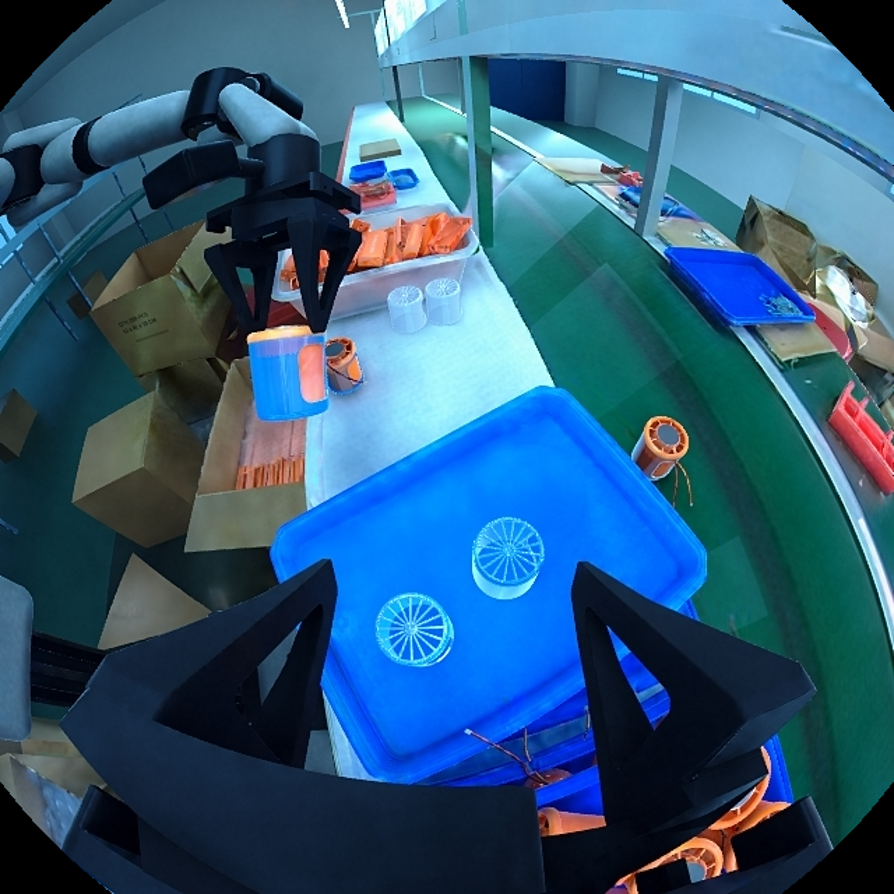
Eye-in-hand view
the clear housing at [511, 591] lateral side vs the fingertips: right
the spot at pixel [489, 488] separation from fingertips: 25.2 cm
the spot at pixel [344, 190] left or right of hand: left
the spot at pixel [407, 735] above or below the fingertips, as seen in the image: below
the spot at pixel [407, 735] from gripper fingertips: 23.5 cm
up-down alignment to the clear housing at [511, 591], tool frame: 12.8 cm down
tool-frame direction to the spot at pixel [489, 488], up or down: down
